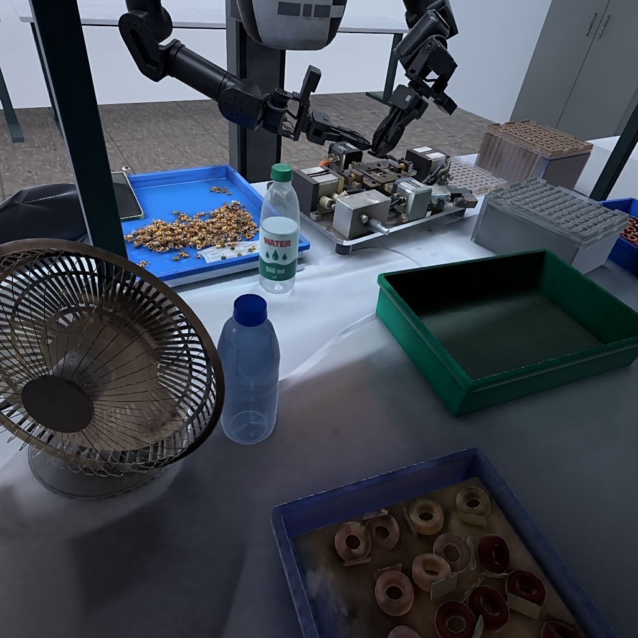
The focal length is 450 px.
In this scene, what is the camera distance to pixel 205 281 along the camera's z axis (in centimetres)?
81.1

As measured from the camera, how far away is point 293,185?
3.149 feet

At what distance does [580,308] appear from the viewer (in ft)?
2.67

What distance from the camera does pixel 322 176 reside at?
3.068ft

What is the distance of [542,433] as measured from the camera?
0.62 meters

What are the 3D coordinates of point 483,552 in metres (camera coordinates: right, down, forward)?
(0.155, 0.219, 0.421)

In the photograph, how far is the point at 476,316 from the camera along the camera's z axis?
2.639ft

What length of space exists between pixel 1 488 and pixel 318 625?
36.8 centimetres

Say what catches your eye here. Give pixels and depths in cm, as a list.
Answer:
- desk fan (99,366): 40.6 cm
- green plastic bin (483,358): 71.9 cm
- machine (370,202): 88.7 cm
- water bottle (273,268): 76.1 cm
- blue bottle (257,334): 45.7 cm

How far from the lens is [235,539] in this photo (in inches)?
18.51

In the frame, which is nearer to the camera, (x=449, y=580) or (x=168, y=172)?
(x=449, y=580)

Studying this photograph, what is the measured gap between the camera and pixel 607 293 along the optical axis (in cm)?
76.8

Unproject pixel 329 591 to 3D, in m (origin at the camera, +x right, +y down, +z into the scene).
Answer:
(0.010, 0.244, 0.403)

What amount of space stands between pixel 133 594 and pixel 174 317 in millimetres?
274

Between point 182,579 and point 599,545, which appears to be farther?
point 599,545

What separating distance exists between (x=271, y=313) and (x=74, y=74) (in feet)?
1.37

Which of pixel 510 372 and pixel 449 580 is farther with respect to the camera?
pixel 510 372

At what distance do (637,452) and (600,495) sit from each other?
0.11 m
